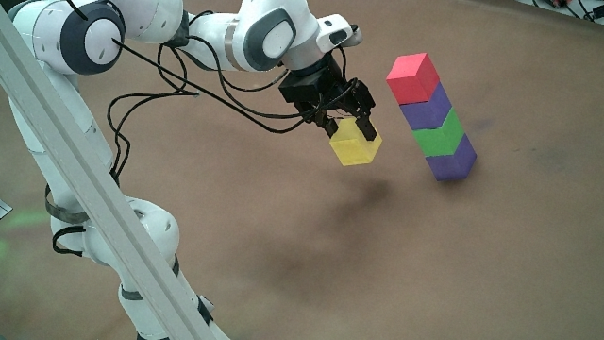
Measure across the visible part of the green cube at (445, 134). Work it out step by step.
True size ≈ 8.0 cm
Edges: (421, 149), (461, 125)
Size in pixels = √((461 - 421)² + (149 - 125)²) = 47 px
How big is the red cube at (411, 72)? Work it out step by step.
True size ≈ 8.3 cm
Edges: (409, 55), (416, 102)
Size in pixels = √((416 - 409)² + (102 - 55)²) = 48 px
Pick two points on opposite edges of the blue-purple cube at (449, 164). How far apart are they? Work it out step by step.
True size ≈ 8.3 cm
Edges: (434, 174), (473, 150)
Size in pixels = √((473 - 434)² + (174 - 150)²) = 46 px
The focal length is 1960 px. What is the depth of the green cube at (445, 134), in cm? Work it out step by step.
Distance from the camera = focal length · true size / size in pixels = 1960 · 8.0 / 47 = 333.6 cm
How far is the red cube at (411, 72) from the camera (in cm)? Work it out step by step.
Distance from the camera = focal length · true size / size in pixels = 1960 · 8.3 / 48 = 338.9 cm
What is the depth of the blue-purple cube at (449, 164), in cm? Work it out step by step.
Distance from the camera = focal length · true size / size in pixels = 1960 · 8.3 / 46 = 353.7 cm
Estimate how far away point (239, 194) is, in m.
3.719
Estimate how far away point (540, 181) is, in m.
3.326
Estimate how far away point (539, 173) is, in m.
3.345
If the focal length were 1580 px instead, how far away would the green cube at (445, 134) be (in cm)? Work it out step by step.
Distance from the camera = focal length · true size / size in pixels = 1580 · 8.0 / 47 = 268.9 cm
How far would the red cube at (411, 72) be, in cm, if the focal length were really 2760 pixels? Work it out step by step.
Distance from the camera = focal length · true size / size in pixels = 2760 · 8.3 / 48 = 477.3 cm
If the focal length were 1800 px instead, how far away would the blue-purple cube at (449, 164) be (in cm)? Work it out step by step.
Distance from the camera = focal length · true size / size in pixels = 1800 · 8.3 / 46 = 324.8 cm
